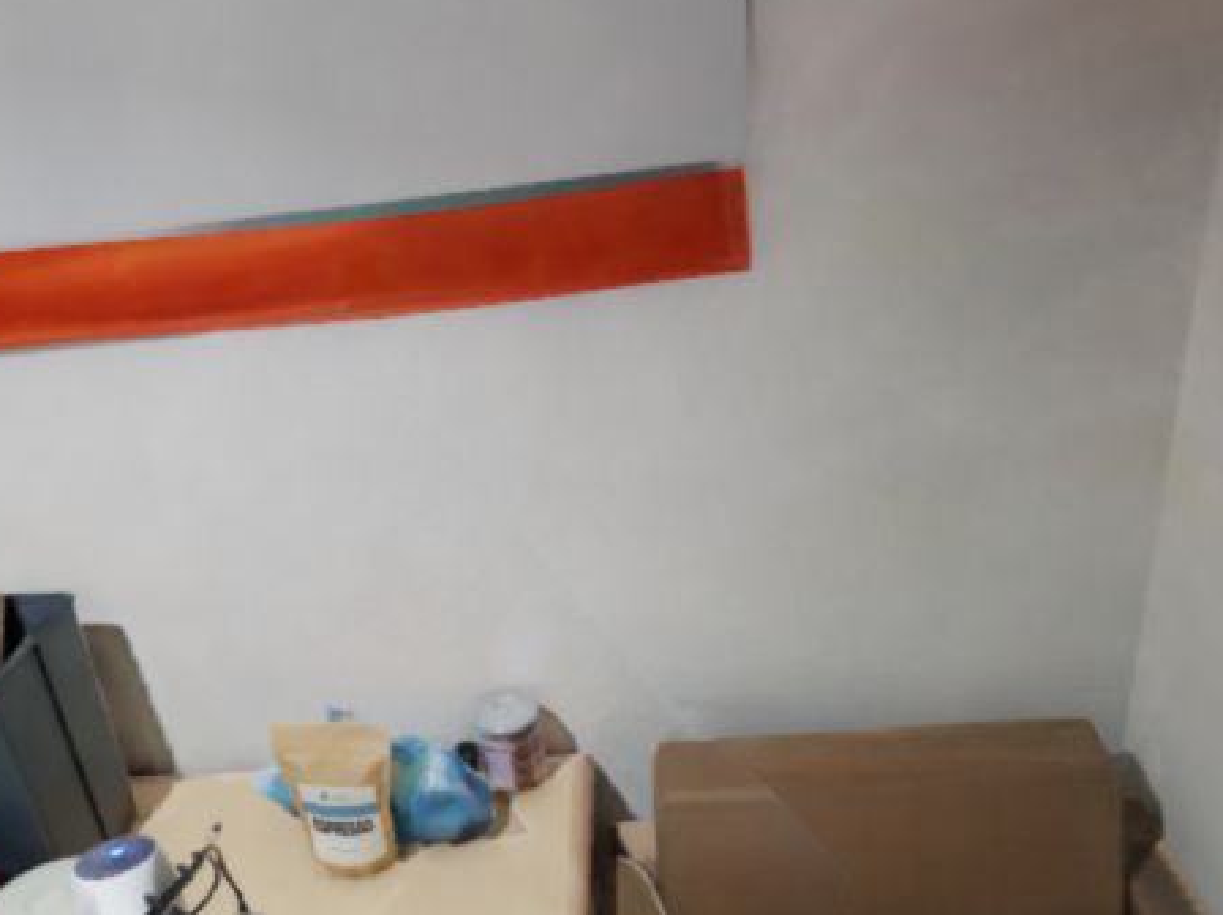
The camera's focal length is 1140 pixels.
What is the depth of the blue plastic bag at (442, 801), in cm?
146.6
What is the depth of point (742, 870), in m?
1.445
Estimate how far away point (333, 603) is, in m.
1.547
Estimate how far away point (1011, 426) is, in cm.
139.7
